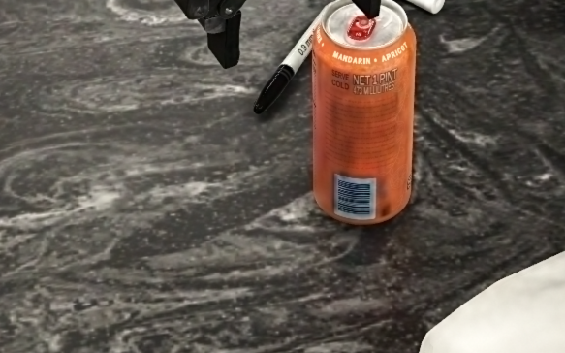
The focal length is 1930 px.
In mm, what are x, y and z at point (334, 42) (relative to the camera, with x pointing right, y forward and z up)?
(33, 1208, 84)

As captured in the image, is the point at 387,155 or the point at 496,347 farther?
the point at 387,155

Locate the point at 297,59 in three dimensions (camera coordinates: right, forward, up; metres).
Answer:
(0.011, 1.422, 0.086)

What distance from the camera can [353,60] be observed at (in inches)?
47.52

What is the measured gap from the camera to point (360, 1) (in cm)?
111.9

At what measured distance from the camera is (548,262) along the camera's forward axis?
0.982 meters

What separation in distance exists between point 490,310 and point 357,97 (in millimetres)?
299

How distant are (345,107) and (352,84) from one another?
0.020 meters

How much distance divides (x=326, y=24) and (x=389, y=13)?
0.135ft

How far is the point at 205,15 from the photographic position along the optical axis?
104.1cm

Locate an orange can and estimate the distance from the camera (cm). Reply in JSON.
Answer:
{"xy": [355, 160], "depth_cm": 126.0}

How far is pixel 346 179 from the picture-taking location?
50.14 inches

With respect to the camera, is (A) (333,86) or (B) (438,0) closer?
(A) (333,86)

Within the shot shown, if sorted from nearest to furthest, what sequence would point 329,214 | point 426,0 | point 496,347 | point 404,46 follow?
point 496,347
point 404,46
point 329,214
point 426,0

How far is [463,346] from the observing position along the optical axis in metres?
0.941

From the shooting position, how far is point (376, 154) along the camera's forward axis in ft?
4.123

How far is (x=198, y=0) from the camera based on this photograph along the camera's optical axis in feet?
3.383

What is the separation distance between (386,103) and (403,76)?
21 mm
